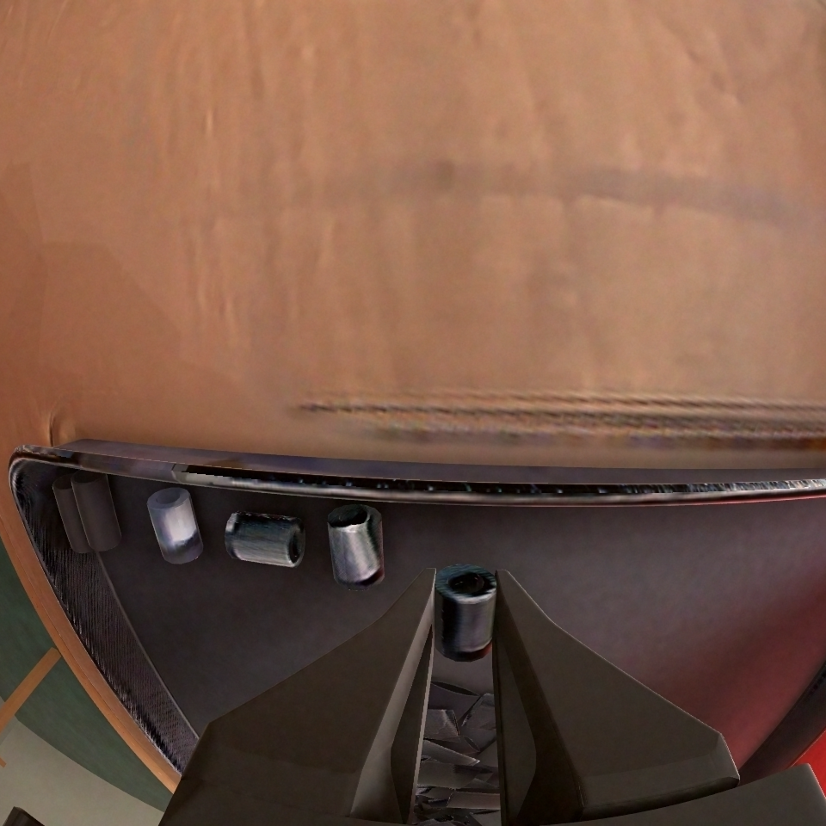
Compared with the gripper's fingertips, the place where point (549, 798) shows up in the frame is lower.
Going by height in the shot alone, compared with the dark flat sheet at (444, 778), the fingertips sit higher.
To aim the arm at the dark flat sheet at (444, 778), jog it 0.7cm to the left and 13.4cm down.
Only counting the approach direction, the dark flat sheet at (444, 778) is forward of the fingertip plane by 0.5cm.
